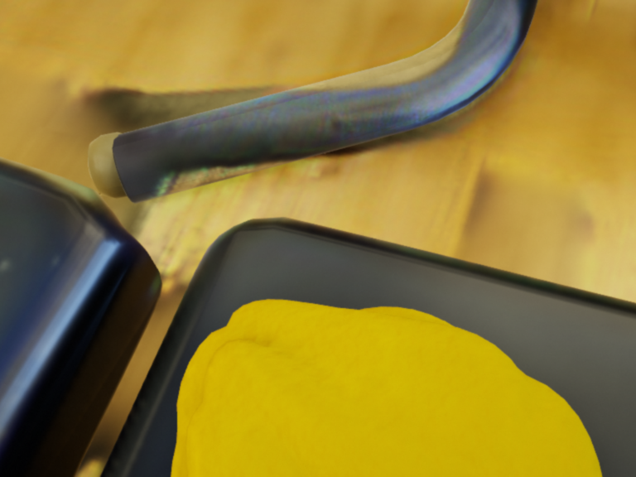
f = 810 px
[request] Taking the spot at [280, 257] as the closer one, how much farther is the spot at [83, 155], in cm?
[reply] 65.4
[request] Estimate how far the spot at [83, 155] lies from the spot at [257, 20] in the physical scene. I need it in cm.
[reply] 24.7
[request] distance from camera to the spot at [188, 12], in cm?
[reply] 94.3
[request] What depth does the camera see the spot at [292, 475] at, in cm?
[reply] 10.7
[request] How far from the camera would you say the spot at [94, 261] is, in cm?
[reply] 20.3
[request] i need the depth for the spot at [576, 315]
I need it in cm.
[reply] 18.0
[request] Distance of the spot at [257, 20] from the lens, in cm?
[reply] 91.8
